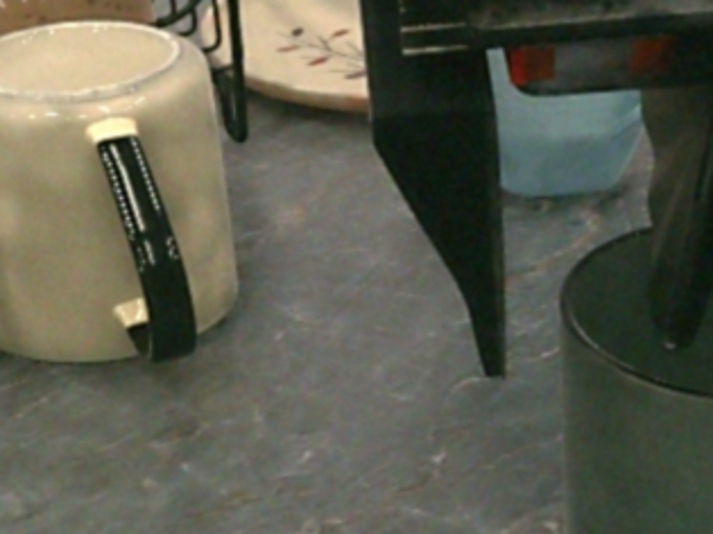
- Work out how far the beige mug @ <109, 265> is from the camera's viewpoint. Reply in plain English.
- Roughly 50.9 centimeters.
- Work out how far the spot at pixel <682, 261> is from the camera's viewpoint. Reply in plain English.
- Roughly 33.6 centimeters.
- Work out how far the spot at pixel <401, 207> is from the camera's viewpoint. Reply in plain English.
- Roughly 62.2 centimeters.
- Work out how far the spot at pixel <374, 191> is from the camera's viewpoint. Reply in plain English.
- Roughly 63.6 centimeters.
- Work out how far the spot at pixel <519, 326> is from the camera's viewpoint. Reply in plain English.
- Roughly 53.4 centimeters.
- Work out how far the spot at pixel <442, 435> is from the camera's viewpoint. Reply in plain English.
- Roughly 47.8 centimeters.
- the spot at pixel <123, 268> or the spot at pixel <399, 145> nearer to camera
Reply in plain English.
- Pretty sure it's the spot at pixel <399, 145>.
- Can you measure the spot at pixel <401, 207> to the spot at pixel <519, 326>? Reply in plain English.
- ~10.4 centimeters
